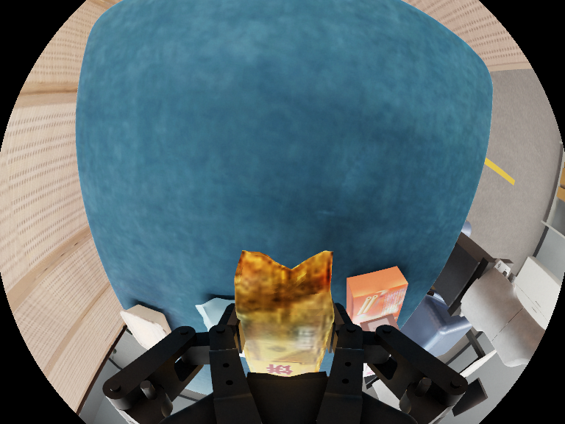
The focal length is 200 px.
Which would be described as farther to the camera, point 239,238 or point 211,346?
point 239,238

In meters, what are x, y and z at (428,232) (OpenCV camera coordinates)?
(0.229, 0.032, 0.253)

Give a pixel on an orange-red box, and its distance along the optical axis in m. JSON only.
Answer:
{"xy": [363, 300], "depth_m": 0.250}

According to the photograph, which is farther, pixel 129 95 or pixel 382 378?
pixel 129 95

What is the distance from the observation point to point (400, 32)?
14.4 cm

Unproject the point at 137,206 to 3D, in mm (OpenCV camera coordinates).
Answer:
(-220, -8, 248)

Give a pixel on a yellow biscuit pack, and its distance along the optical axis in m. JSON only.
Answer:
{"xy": [274, 324], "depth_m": 0.095}

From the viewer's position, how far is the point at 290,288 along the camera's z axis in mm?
100

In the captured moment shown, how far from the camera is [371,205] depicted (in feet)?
0.783

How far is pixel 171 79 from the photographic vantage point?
18.0cm

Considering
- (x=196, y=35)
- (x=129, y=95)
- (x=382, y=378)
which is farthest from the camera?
(x=129, y=95)

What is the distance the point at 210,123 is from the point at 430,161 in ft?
0.935

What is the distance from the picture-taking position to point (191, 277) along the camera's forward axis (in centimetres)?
29.7

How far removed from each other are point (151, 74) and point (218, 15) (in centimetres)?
11.4

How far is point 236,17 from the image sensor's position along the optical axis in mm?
149

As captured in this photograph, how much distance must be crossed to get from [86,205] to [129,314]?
0.794 ft

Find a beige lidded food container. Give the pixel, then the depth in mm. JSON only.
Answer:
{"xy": [143, 313], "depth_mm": 320}

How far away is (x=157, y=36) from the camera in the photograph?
0.151m

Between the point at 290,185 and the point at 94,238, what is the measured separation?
412mm

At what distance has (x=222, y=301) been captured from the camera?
30.1cm
